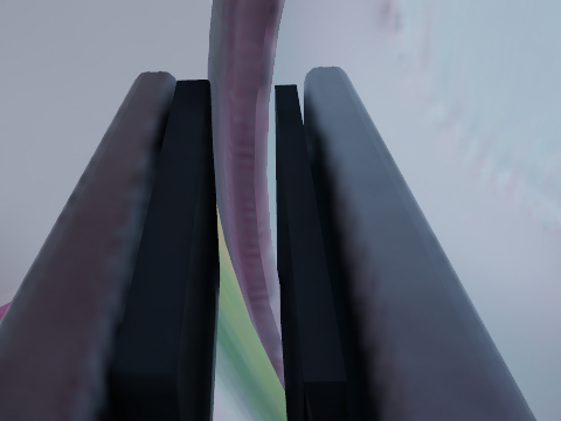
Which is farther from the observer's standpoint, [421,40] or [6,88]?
[6,88]

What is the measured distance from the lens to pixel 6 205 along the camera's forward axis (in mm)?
174

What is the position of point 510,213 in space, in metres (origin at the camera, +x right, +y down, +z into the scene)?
(0.040, 0.000, 0.143)

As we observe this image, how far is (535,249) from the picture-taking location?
0.475 feet

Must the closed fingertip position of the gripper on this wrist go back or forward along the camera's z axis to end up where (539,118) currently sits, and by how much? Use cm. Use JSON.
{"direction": "forward", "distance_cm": 5.8}

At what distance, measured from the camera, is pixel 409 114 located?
12.8cm

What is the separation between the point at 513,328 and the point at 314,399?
10.7 centimetres

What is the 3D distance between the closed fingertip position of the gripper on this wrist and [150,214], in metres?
0.03

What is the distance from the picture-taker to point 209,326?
0.06 metres

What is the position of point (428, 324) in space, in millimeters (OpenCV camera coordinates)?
(7, 5, 40)

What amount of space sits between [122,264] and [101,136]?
13.6 centimetres

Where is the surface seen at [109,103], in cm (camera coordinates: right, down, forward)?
(-3.7, -2.3, 17.5)

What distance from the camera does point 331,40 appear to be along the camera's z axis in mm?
116

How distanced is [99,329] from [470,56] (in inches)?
3.96

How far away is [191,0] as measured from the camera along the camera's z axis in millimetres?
151

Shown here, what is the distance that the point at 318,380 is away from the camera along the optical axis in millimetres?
38

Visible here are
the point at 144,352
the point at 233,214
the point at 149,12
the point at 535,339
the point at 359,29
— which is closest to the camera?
the point at 144,352

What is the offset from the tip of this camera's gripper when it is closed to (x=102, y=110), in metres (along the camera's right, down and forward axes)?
(-0.035, -0.019, 0.095)

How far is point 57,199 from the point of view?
0.17 m

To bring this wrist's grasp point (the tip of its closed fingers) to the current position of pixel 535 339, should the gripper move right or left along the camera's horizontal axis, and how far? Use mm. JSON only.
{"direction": "right", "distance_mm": 46}

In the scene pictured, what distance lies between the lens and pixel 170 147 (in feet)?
0.20

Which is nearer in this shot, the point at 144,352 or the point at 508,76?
the point at 144,352

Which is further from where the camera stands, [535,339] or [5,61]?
[5,61]

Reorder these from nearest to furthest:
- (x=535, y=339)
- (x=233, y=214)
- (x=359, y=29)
1. (x=233, y=214)
2. (x=359, y=29)
3. (x=535, y=339)

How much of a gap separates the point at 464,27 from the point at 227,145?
68 millimetres

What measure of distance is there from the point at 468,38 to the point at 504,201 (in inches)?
1.23
